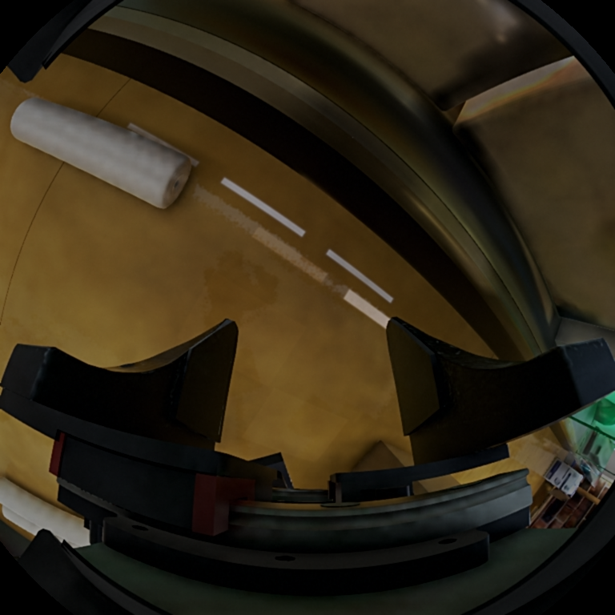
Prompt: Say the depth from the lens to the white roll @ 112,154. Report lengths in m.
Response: 0.181 m

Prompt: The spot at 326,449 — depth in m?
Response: 0.381 m

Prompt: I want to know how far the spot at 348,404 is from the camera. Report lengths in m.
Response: 0.376 m

